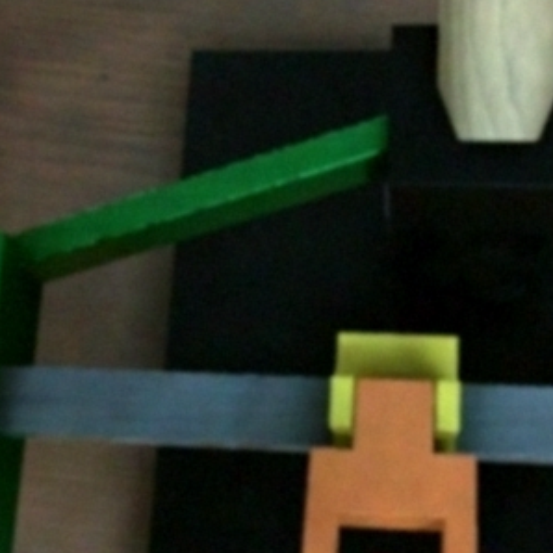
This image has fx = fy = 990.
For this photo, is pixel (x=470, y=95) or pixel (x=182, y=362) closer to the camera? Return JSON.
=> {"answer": "pixel (x=470, y=95)"}
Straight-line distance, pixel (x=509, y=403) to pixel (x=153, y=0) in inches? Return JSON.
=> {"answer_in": 9.0}
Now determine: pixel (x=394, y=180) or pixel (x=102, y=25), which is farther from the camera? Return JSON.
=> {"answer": "pixel (x=102, y=25)"}
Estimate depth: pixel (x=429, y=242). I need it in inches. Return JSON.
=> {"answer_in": 9.0}
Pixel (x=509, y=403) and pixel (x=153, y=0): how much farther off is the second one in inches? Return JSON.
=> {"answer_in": 7.0}
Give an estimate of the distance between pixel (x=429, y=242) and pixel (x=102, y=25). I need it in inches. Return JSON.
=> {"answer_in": 6.7}
